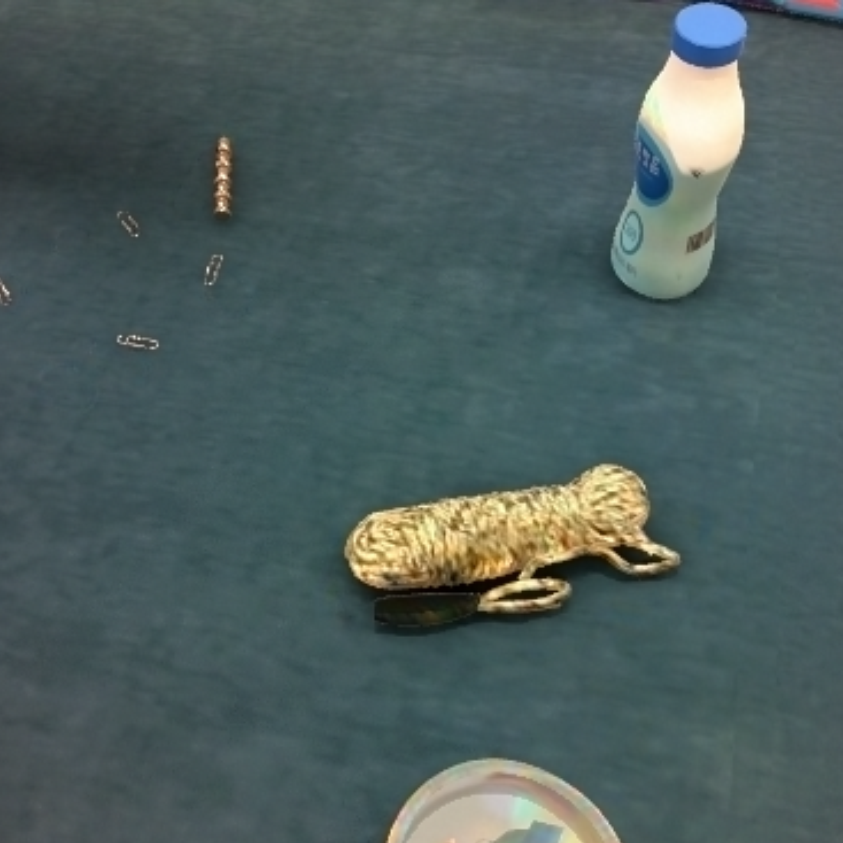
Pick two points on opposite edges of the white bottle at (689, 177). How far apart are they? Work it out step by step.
Actual size ≈ 5.3 cm
Opposite edges: (636, 167), (723, 184)
Size in pixels = √((723 − 636)² + (184 − 167)²) = 89 px
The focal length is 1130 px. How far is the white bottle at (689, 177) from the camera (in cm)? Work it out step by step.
Distance from the camera = focal length × actual size ÷ size in pixels = 1130 × 5.3 ÷ 89 = 67.3 cm
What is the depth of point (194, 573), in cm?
64.1
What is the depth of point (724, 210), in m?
0.796
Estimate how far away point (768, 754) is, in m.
0.575
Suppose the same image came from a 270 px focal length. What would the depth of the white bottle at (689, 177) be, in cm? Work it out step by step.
Distance from the camera = focal length × actual size ÷ size in pixels = 270 × 5.3 ÷ 89 = 16.1 cm
